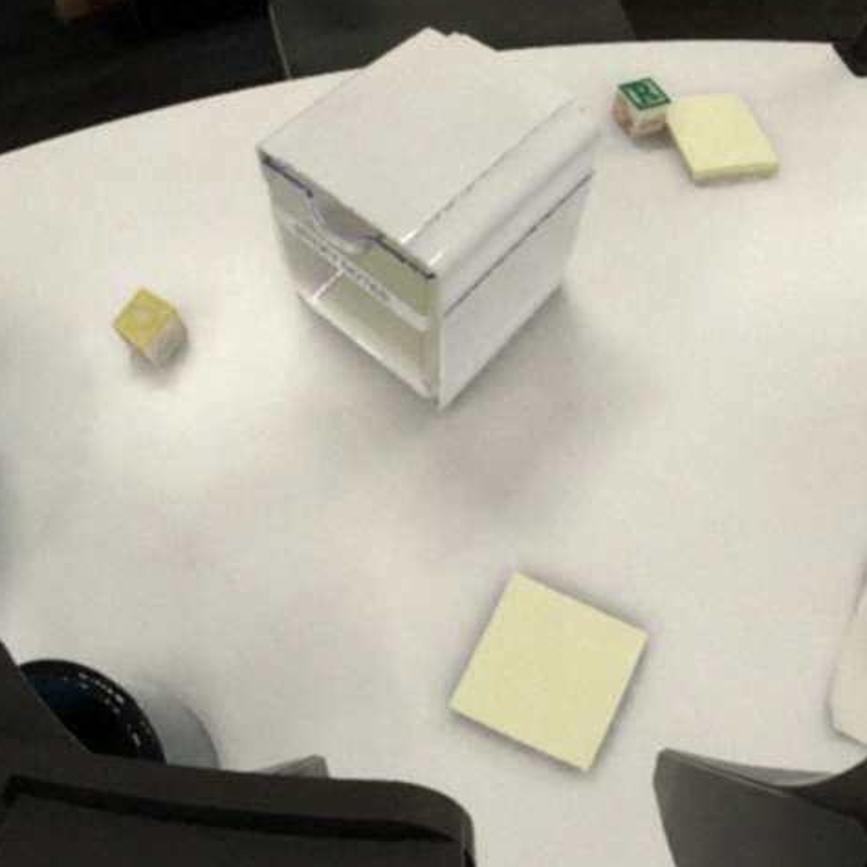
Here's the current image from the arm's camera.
Query: How wide does the yellow sticky notes near [537, 664] measure in mm? Number only.
Result: 77
Query: Please tell me whether the yellow sticky notes near [537, 664] or the white box near [426, 180] is farther from the camera.
Result: yellow sticky notes
Query: How far apart, point to point, are the white box near [426, 180] and the yellow sticky notes near [537, 664] in mm? Number only.
Result: 234
